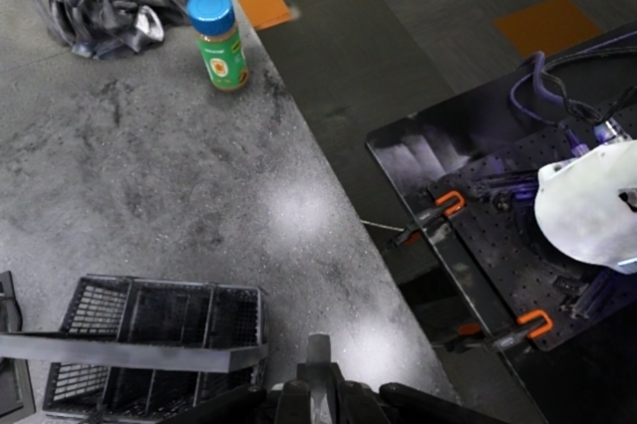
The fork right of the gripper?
No.
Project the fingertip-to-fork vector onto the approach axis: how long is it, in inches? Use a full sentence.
Ignoring sideways offset, the fork is ahead of the fingertips along the gripper's pointing direction by 3.9 in.
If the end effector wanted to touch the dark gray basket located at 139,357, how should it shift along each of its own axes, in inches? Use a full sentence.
The fingertips will meet the dark gray basket located at 139,357 after a gripper-frame move of 5.2 in to the left, 0.1 in up and 1.4 in forward.
